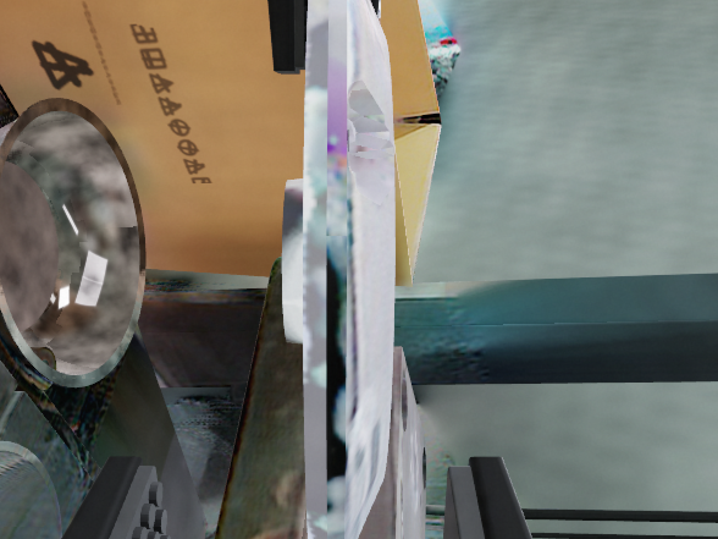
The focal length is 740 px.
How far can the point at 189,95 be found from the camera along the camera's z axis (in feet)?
1.973

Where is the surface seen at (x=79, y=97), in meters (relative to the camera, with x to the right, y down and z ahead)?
(-0.232, -0.143, 0.618)

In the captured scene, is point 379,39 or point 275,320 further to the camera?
point 275,320

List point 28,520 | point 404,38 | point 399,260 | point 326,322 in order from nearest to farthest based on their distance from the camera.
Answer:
point 326,322
point 28,520
point 399,260
point 404,38

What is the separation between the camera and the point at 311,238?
0.109m

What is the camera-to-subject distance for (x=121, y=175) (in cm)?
65.5

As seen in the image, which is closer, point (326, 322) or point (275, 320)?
point (326, 322)

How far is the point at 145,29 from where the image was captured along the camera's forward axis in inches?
22.15

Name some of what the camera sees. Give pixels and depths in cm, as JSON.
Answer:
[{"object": "metal bowl", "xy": [27, 183], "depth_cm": 61.5}, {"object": "white disc", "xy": [341, 392], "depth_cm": 11.2}]

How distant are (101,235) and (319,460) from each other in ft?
1.987

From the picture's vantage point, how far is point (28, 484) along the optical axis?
42.4 cm

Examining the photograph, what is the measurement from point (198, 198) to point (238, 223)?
1.81 inches

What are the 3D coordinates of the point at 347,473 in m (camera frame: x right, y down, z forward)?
(-0.002, 0.033, 0.119)

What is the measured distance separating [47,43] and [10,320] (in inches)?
9.13

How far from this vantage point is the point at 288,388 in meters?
0.282

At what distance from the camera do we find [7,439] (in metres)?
0.471

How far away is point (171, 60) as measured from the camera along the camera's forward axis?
579mm

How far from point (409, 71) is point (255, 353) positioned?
0.621 m
